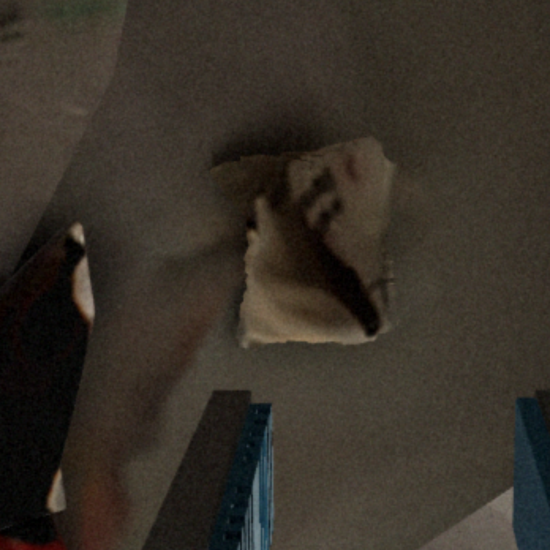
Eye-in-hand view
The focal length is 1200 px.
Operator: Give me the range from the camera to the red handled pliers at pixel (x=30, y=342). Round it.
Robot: 9in, roughly.
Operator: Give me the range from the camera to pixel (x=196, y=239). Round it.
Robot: 10in, roughly.
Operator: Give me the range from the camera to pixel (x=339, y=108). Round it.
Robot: 10in, roughly.
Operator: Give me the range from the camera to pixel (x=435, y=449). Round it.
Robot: 12in, roughly.
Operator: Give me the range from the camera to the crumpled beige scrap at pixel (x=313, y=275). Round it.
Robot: 10in, roughly.
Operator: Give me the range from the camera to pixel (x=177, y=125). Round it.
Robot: 10in, roughly.
